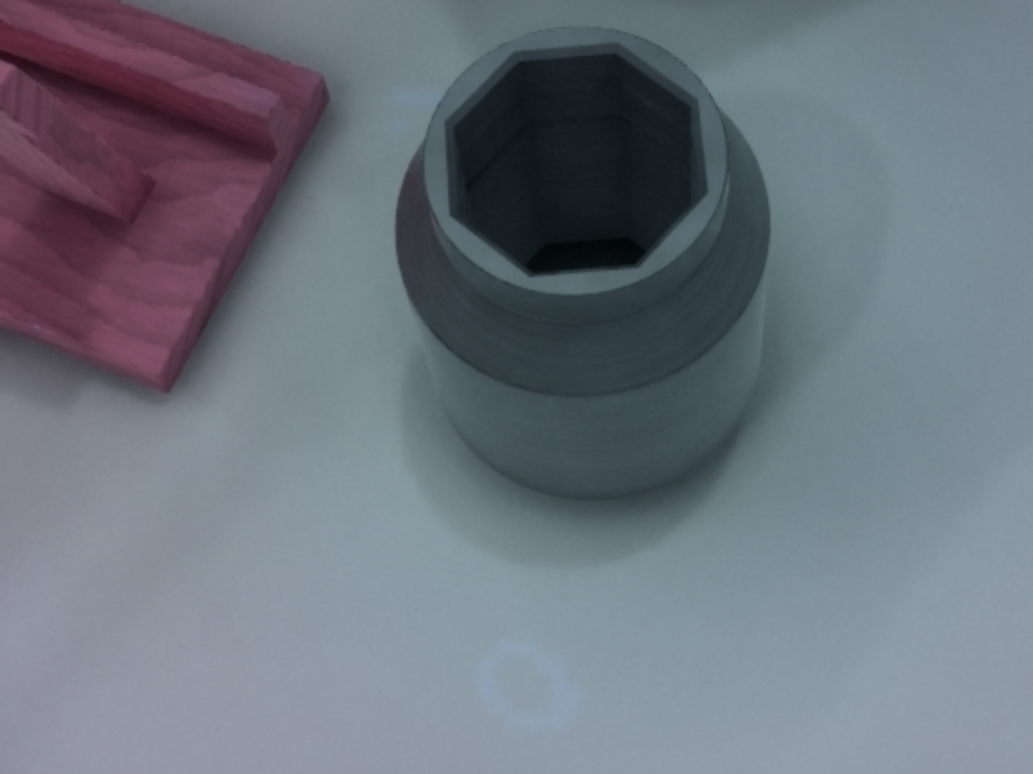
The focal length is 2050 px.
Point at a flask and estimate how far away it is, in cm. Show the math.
Location: (594, 171)
Edges: (398, 263), (768, 263)
Apparent size = 768 − 398 = 370 px
True size ≈ 5.0 cm
Depth = focal length × true size ÷ apparent size = 2050 × 5.0 ÷ 370 = 27.7 cm
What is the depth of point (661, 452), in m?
0.30
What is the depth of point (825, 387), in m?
0.32
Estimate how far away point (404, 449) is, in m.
0.32
